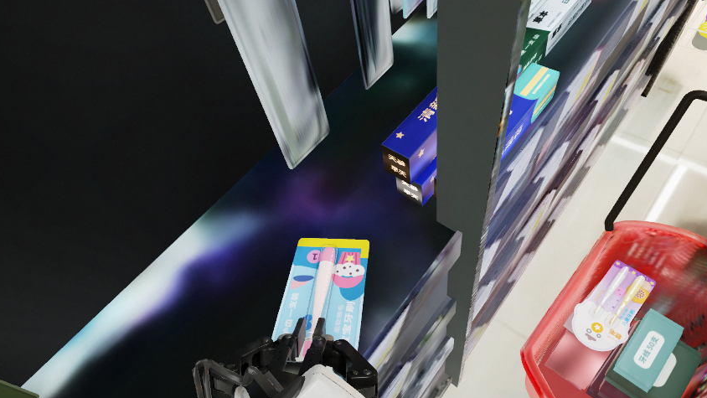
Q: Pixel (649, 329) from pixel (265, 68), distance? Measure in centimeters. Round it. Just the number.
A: 104
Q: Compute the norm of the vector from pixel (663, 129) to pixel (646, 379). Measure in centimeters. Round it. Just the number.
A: 50
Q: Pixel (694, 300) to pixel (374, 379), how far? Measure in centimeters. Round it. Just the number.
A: 100
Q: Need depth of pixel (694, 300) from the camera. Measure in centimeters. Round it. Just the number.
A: 103
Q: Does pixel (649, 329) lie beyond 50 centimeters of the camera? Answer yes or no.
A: Yes
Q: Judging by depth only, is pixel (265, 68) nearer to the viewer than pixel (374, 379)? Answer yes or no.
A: Yes
